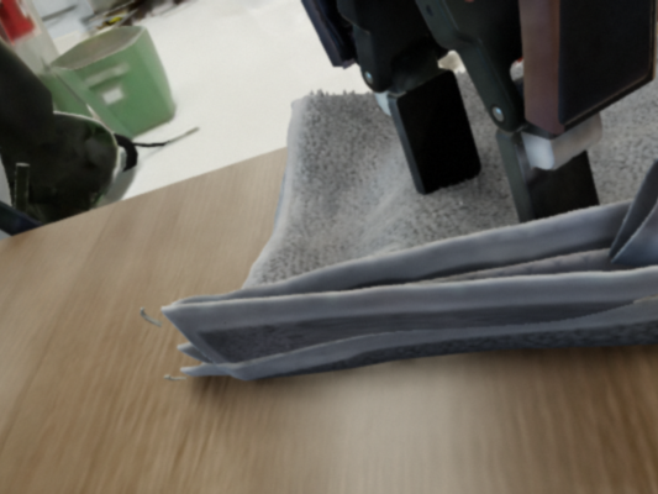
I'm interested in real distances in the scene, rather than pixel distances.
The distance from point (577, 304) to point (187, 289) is 171 millimetres.
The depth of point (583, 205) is 253 millimetres.
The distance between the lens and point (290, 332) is 251 millimetres.
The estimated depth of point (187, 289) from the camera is 352 millimetres.
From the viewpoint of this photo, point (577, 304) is 221 millimetres away.
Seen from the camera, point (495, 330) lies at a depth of 241 millimetres.
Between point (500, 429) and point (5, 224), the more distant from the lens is point (5, 224).
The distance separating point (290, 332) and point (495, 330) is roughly 53 millimetres.
